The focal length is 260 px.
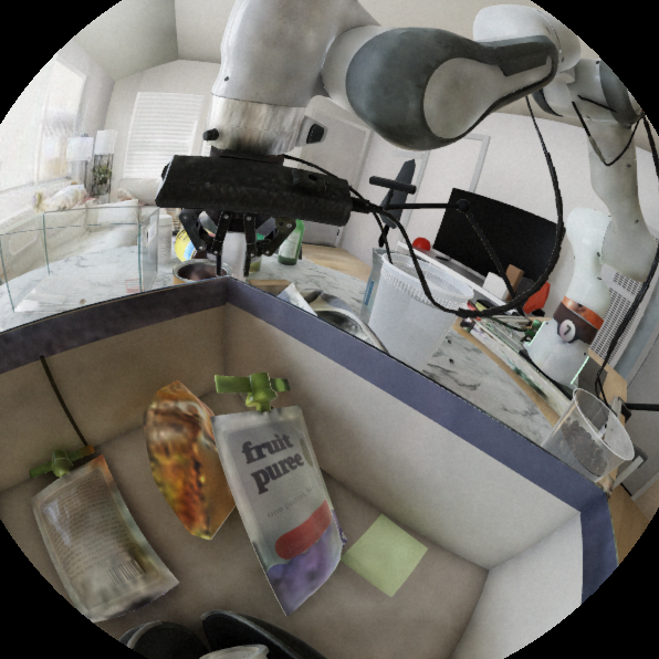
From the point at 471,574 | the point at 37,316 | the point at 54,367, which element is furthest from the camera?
the point at 37,316

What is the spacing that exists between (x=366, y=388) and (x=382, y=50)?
20.8 centimetres

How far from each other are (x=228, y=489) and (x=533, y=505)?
0.611 feet

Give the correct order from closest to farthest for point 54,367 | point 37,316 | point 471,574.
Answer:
point 54,367
point 471,574
point 37,316

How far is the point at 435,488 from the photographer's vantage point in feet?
0.470

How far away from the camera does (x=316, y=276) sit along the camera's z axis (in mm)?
579

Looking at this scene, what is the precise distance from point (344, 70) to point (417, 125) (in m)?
0.072

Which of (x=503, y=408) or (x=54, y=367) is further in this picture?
(x=503, y=408)

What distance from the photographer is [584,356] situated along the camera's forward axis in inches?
14.82

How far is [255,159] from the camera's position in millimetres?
169

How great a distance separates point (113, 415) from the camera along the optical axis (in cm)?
14.6

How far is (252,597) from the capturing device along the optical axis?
9.4 centimetres

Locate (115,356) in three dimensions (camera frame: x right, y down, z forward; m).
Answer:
(-0.144, 0.019, 0.135)

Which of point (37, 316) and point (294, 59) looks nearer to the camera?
point (294, 59)

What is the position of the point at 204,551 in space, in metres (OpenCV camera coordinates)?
(-0.079, 0.142, 0.111)

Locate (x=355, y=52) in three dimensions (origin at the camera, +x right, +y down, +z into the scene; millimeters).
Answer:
(18, -184, 104)

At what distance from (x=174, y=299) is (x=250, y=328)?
0.063 metres

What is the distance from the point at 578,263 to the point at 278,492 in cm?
65.2

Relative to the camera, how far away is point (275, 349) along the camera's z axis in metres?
0.189

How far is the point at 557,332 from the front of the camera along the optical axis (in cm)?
41.6

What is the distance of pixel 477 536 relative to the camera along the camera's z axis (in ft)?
0.416

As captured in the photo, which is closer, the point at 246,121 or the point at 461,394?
the point at 246,121

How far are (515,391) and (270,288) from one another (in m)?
0.475
